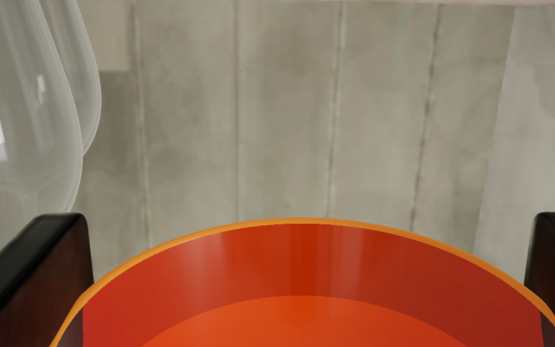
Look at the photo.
Pixel (214,0) is at a depth of 354mm.
A straight line from pixel (104,91) to pixel (321,95) would be 143mm long.
Relative to the camera, pixel (198,128) sits at a depth of 384mm.
As the crow flies, pixel (442,121) to pixel (198,128) is 166mm.
Going straight from pixel (20,277) to pixel (214,0) covers 306mm.
The camera sees pixel (104,91) at a depth of 373mm.
As far as I can tell, pixel (20,277) is 73mm from the camera.
